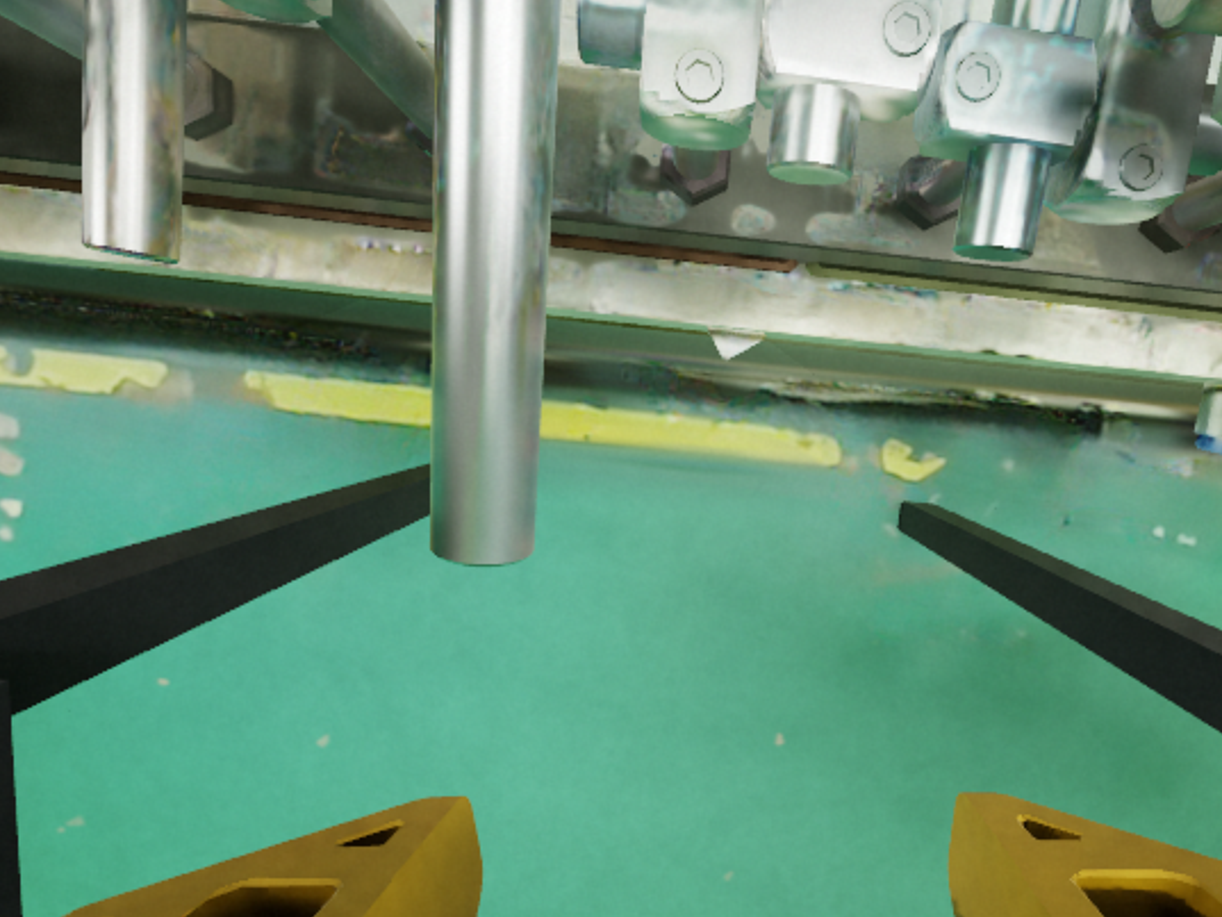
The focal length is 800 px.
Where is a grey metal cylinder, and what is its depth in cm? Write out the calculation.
Location: (490, 76)
Edge pixels: (432, 277), (547, 279)
Apparent span = sqrt((547 - 432)^2 + (279 - 277)^2) = 115 px
Actual span: about 2.4 cm
Depth = focal length * actual span / apparent span = 800 * 2.4 / 115 = 16.7 cm
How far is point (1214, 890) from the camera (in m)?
0.067
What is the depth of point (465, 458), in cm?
17.7
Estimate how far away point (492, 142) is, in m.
0.158
